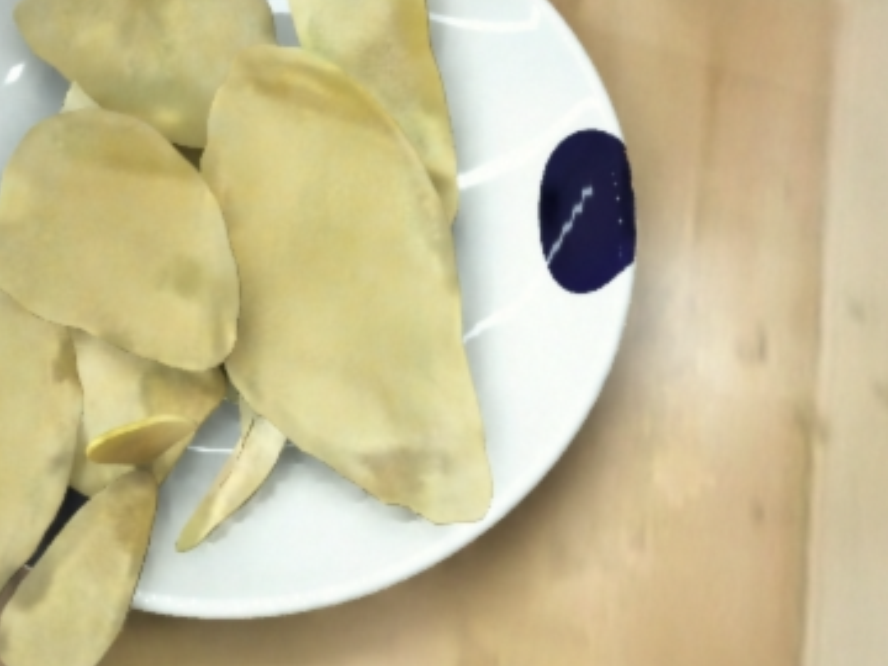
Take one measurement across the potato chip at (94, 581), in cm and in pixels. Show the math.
Physical size ≈ 1.7 cm
Edge pixels: (49, 547), (130, 608)
Apparent size = √((130 - 49)² + (608 - 547)²) = 101 px
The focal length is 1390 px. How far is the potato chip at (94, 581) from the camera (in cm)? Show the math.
Depth = focal length × physical size / apparent size = 1390 × 1.7 / 101 = 23.4 cm
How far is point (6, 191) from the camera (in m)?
0.242
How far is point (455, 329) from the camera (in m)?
0.240
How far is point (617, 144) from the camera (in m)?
0.245
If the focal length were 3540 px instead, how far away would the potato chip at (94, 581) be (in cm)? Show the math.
Depth = focal length × physical size / apparent size = 3540 × 1.7 / 101 = 59.6 cm
